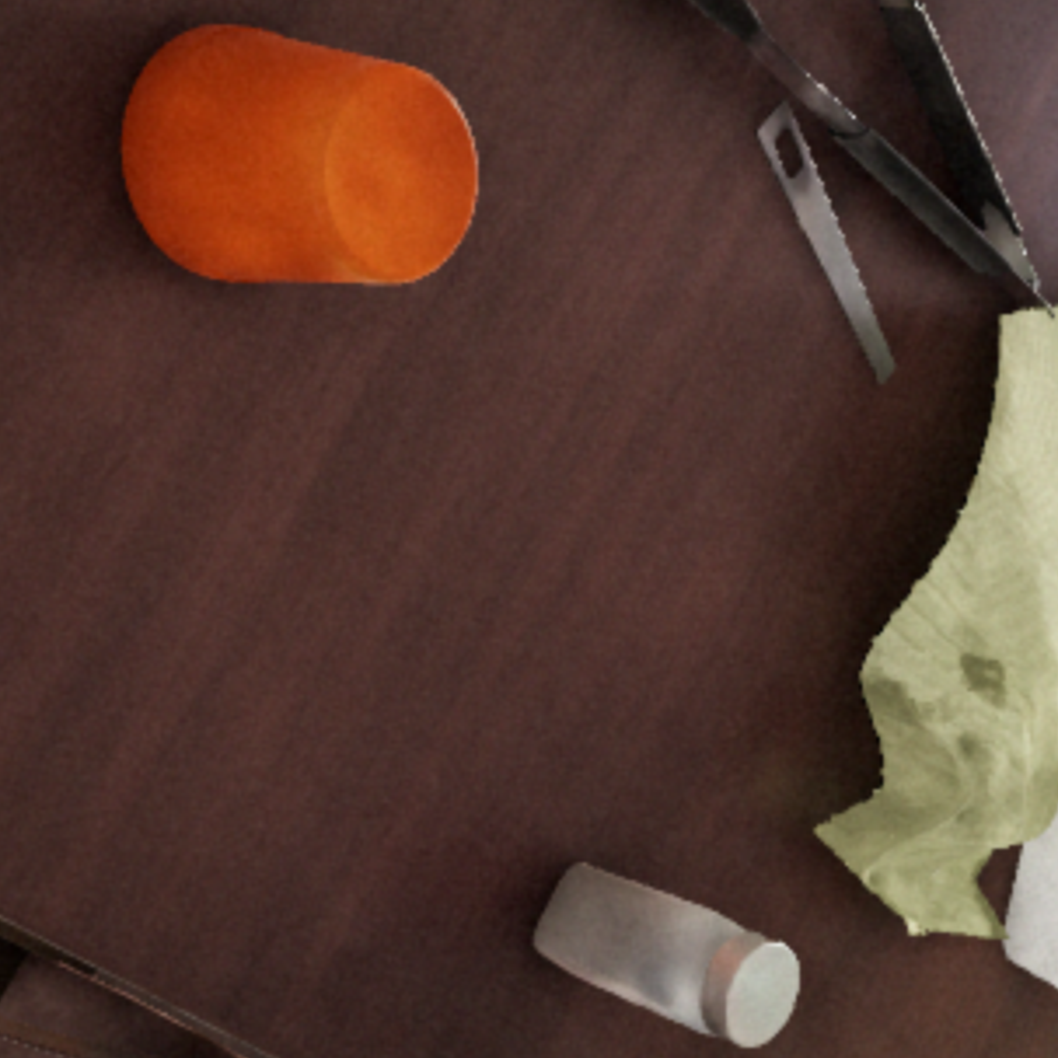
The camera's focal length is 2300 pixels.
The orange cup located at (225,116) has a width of 7 cm.
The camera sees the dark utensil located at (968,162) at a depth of 98 cm.
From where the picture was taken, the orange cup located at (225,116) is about 67 cm away.
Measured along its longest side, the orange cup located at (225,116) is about 11 cm.
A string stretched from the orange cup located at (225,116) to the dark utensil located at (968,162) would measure 40 cm.
